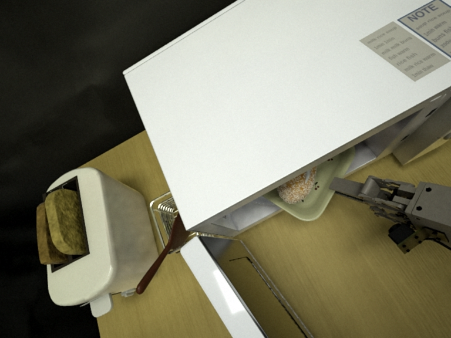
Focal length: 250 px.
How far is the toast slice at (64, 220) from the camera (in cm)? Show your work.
Actual span ≈ 10.8 cm
Edges: (59, 189), (70, 254)
Span in pixels = √((70 − 59)² + (254 − 189)²) = 66 px
Distance = focal length × actual span / span in pixels = 250 × 10.8 / 66 = 40.9 cm
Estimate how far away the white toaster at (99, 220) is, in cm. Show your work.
Actual span ≈ 24.2 cm
Edges: (96, 168), (105, 313)
Span in pixels = √((105 − 96)² + (313 − 168)²) = 145 px
Distance = focal length × actual span / span in pixels = 250 × 24.2 / 145 = 41.7 cm
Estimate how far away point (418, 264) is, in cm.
41.7
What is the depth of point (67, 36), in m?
0.391
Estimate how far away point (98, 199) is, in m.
0.427
